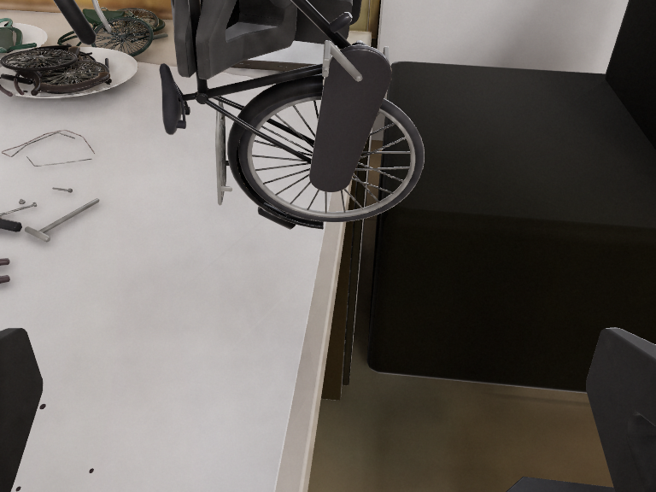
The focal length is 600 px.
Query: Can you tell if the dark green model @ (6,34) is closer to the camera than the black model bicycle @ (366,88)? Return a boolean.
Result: false
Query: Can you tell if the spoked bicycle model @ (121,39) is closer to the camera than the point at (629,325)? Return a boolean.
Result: true
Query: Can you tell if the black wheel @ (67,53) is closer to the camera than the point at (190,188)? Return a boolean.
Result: false
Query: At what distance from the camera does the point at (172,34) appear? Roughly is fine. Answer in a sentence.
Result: The distance from the camera to the point at (172,34) is 71 centimeters.
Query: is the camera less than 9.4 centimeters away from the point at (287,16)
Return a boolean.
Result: false
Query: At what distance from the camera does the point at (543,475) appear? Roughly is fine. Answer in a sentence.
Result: The point at (543,475) is at a depth of 108 centimeters.
